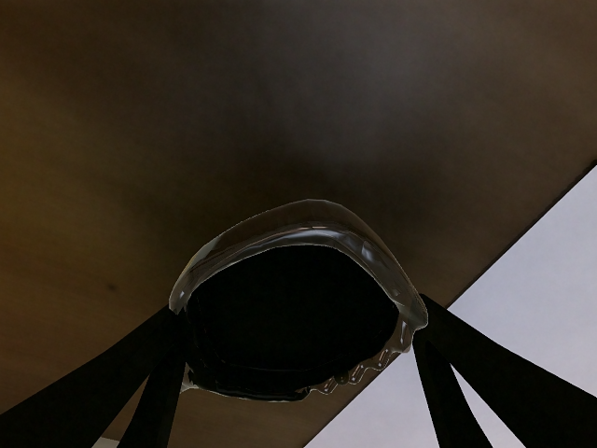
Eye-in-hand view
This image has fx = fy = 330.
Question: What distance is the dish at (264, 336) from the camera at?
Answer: I'd say 0.11 m.

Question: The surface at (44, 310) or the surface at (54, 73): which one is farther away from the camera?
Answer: The surface at (44, 310) lies farther out.

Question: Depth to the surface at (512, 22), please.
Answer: It's 0.10 m away.

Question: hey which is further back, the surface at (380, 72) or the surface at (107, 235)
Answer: That would be the surface at (107, 235).

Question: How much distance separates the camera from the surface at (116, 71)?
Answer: About 0.11 m.

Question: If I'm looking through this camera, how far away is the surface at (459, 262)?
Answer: Its depth is about 0.15 m.

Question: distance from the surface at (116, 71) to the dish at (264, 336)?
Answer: About 0.10 m.

